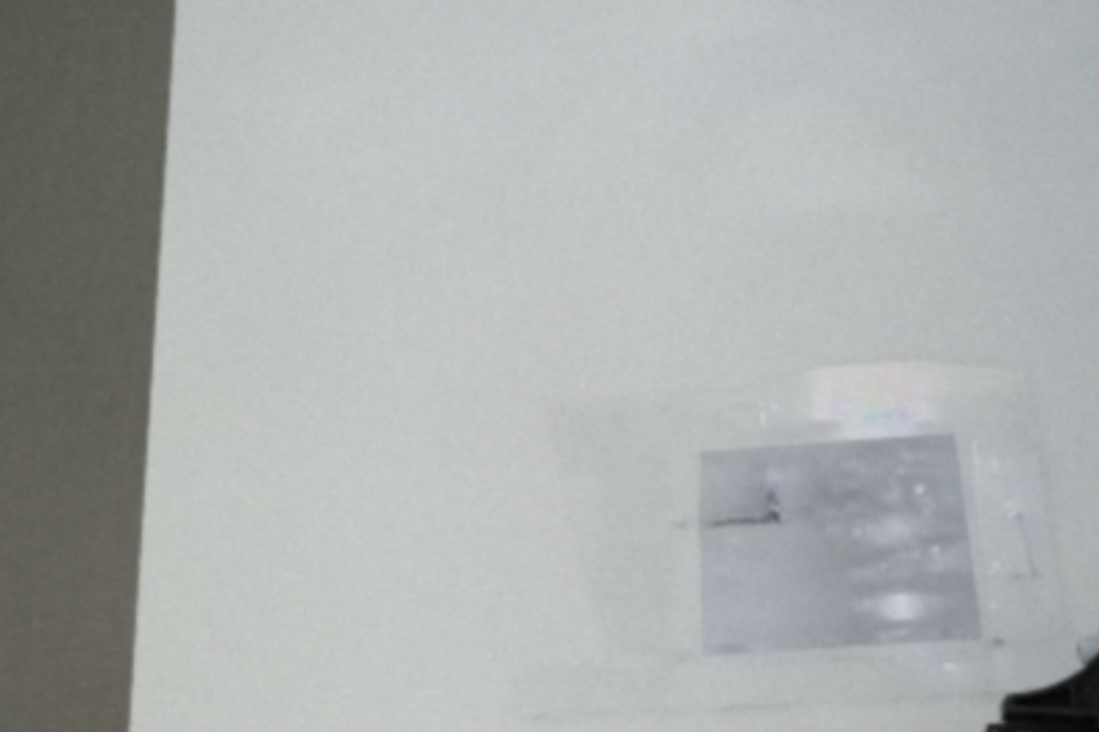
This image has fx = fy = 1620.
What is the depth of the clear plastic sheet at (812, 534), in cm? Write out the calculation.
Physical span ≈ 31.2 cm
Edge pixels: (581, 549), (1046, 520)
Span in pixels = √((1046 − 581)² + (549 − 520)²) = 466 px
Depth = focal length × physical span / span in pixels = 1620 × 31.2 / 466 = 108.5 cm
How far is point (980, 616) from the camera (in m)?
1.063
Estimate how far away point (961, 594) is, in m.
1.068
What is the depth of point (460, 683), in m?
1.061
